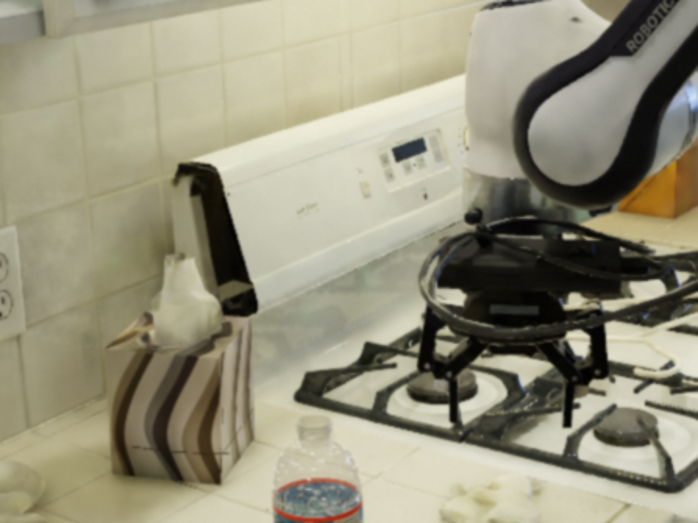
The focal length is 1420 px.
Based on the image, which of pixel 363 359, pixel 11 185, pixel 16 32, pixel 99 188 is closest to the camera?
pixel 16 32

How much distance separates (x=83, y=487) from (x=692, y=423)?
0.634m

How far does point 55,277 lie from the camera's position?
4.808 feet

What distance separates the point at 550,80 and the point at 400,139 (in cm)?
81.0

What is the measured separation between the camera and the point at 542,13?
3.367 ft

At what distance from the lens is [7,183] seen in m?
1.393

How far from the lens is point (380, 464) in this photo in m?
1.378

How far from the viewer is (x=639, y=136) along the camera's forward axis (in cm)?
92.2

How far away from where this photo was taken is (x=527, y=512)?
4.067ft

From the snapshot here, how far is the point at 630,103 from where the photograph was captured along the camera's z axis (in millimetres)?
918

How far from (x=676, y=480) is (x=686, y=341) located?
39.9 centimetres

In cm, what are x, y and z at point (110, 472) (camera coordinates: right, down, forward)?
(-23.1, 20.4, 137.6)

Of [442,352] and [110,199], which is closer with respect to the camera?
[110,199]

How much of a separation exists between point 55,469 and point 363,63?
0.718 metres

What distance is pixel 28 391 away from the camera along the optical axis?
146.1 centimetres

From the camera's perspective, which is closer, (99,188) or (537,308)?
(537,308)

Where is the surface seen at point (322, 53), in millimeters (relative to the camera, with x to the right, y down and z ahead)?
(-33, -258, 1771)
